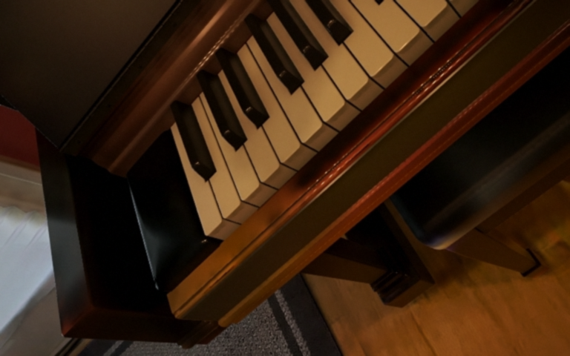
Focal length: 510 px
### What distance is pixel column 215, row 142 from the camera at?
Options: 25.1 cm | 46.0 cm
46.0 cm

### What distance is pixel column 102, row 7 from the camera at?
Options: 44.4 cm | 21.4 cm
44.4 cm

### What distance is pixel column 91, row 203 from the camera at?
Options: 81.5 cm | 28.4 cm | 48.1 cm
48.1 cm

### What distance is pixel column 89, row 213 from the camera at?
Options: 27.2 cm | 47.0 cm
47.0 cm

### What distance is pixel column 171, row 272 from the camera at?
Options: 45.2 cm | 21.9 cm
45.2 cm

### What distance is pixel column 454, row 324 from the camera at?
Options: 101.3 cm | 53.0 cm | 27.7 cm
101.3 cm

